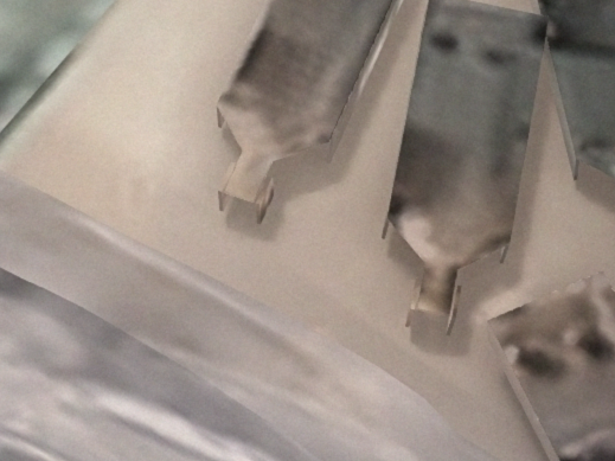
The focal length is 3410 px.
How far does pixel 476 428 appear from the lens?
0.328m

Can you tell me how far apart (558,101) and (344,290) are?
1.14 inches

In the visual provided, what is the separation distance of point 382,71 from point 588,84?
2.2cm

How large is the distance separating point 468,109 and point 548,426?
0.120 ft

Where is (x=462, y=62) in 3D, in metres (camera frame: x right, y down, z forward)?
(0.015, -0.017, 0.340)

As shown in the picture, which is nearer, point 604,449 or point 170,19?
point 604,449

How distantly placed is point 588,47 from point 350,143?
0.084 ft

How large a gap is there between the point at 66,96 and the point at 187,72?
0.49 inches

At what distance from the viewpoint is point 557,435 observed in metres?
0.317

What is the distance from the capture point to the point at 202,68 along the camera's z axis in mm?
348

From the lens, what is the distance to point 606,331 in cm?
32.1

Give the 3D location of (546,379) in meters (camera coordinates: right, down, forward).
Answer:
(0.022, 0.014, 0.320)

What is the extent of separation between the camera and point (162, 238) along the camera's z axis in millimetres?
338

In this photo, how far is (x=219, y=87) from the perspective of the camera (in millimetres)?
347

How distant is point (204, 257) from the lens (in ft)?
1.106

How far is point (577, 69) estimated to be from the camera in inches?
13.40

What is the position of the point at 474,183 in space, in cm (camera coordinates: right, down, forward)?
(1.6, -0.5, 33.4)

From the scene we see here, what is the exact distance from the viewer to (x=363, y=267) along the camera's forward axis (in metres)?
0.336

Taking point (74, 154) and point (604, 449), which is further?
point (74, 154)

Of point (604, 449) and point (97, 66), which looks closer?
point (604, 449)
